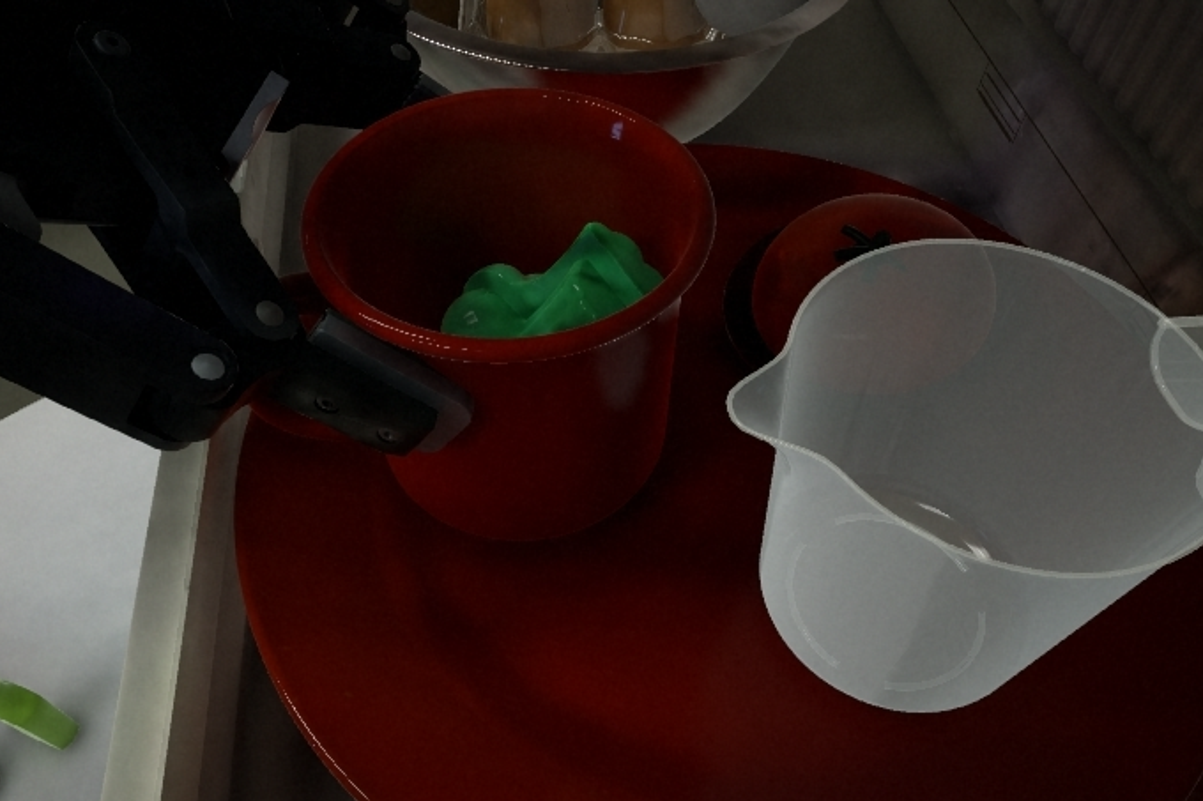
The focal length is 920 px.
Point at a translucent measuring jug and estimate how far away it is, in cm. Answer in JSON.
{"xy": [1030, 381], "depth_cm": 21.3}
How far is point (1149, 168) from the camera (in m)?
0.277
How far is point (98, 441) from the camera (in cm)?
93.7
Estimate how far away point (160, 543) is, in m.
0.219
